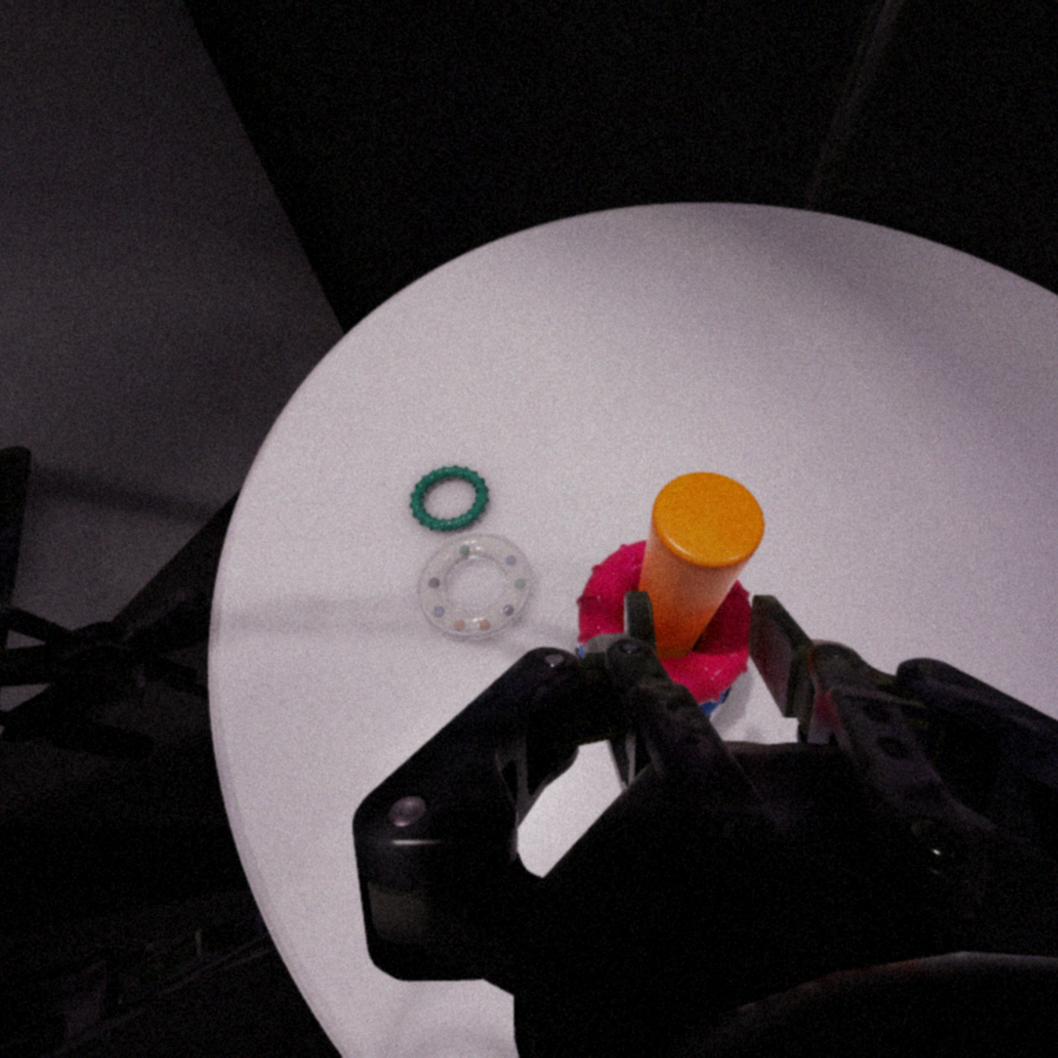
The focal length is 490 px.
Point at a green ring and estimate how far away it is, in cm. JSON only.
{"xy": [460, 473], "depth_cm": 41.1}
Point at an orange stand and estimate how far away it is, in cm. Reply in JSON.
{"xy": [718, 510], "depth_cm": 17.7}
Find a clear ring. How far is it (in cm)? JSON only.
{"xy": [433, 598], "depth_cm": 34.0}
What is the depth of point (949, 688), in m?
0.106
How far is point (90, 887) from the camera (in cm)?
43.7
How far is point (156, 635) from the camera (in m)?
0.396
